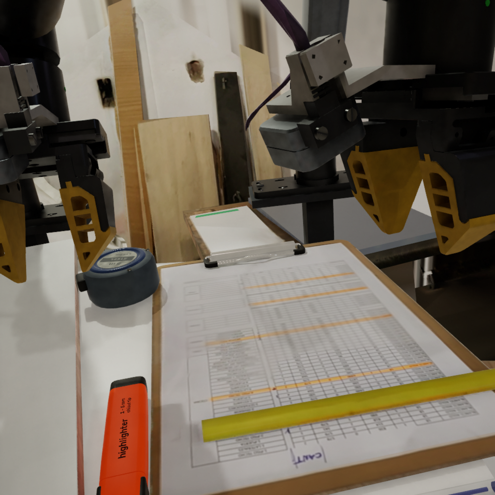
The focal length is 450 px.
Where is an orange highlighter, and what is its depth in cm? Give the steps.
Pixel: (125, 466)
Edge pixels: (101, 453), (148, 453)
Span in pixels = 148 − 101 = 47 px
Real span ≈ 2.5 cm
Distance = focal length × real span / span in pixels = 450 × 2.5 / 47 = 23.9 cm
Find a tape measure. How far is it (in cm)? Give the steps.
Pixel: (117, 283)
Edge pixels: (77, 287), (157, 268)
Span in pixels = √((157 − 77)² + (287 − 268)²) = 82 px
Real span ≈ 7.5 cm
Distance = focal length × real span / span in pixels = 450 × 7.5 / 82 = 41.2 cm
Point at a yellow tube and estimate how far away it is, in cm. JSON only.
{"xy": [276, 414], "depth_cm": 27.9}
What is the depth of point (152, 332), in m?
0.386
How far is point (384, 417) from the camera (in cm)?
27.6
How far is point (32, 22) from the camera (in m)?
0.264
